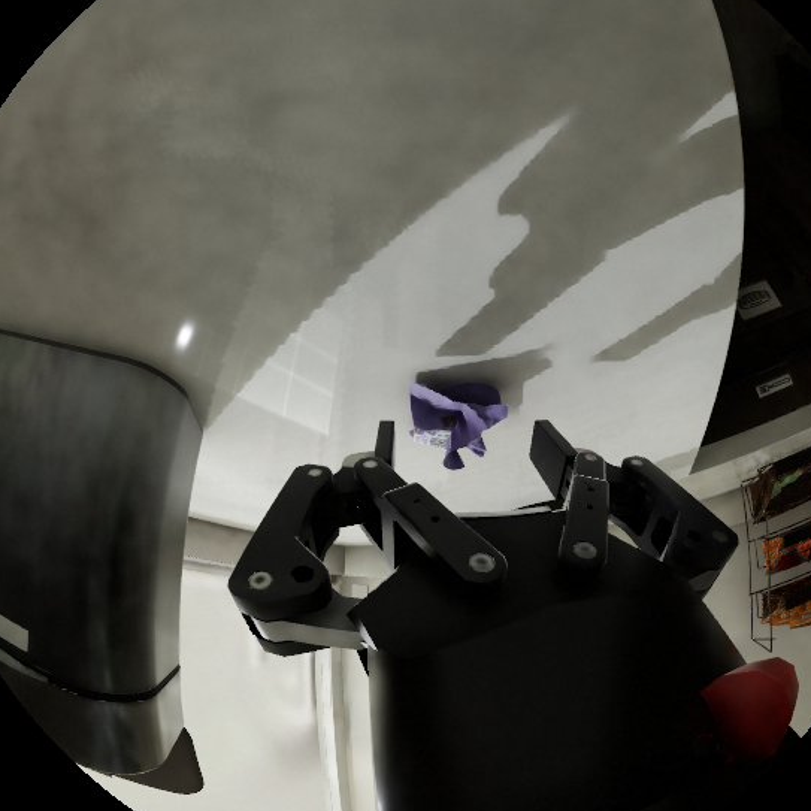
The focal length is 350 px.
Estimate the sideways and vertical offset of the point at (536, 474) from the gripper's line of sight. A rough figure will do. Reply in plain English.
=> Aligning the claw with the point at (536, 474) in the gripper's frame takes 4 inches right and 4 inches down.
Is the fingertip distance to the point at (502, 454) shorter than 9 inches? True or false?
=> True.
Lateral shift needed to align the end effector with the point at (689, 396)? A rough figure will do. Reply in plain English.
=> The side-to-side move that centers the gripper on the point at (689, 396) is 6 inches right.
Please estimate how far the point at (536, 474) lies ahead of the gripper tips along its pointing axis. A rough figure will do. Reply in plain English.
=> Along where the gripper points, the separation between its tips and the point at (536, 474) is 5 inches.
